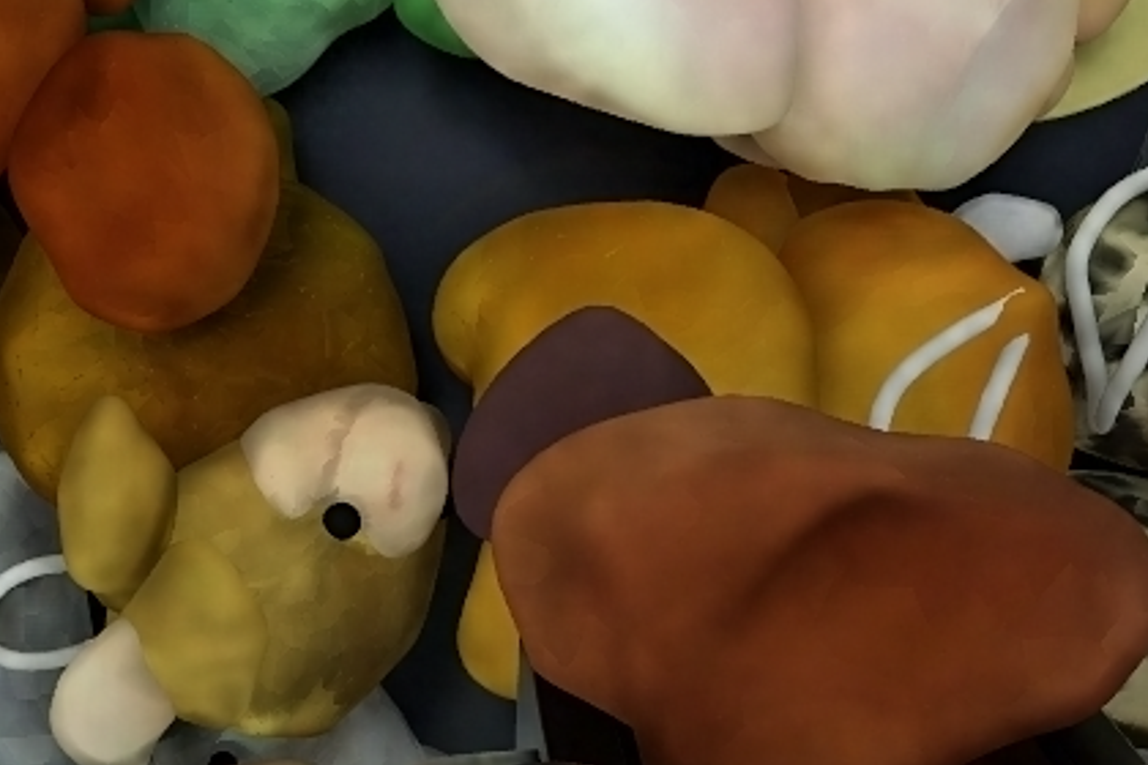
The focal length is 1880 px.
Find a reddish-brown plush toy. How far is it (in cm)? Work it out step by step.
Position in the image: (818, 575)
Edges: (459, 517), (1059, 729)
Apparent size = sqrt((1059 - 459)^2 + (729 - 517)^2) = 636 px
True size ≈ 4.7 cm
Distance = focal length * true size / apparent size = 1880 * 4.7 / 636 = 13.9 cm
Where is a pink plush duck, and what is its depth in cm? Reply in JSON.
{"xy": [955, 1], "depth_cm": 19.1}
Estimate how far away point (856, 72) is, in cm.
18.9
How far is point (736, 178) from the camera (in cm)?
22.2
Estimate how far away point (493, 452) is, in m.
0.149
